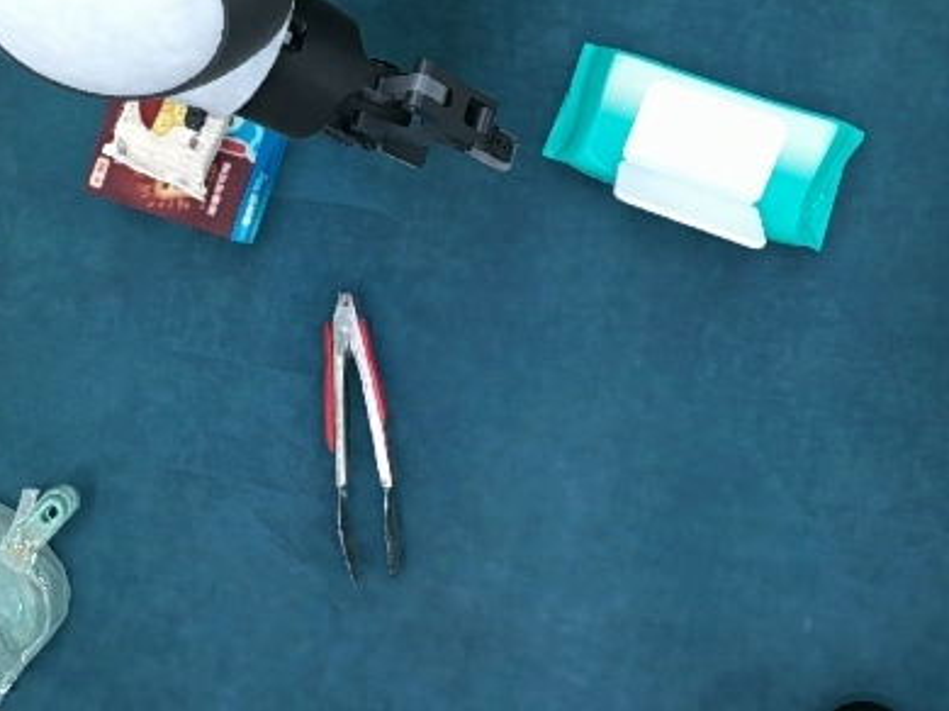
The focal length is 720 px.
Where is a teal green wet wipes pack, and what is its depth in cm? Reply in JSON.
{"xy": [677, 137], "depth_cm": 51.2}
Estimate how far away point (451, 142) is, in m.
0.40
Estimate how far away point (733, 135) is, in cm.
50.6
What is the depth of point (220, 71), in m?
0.21
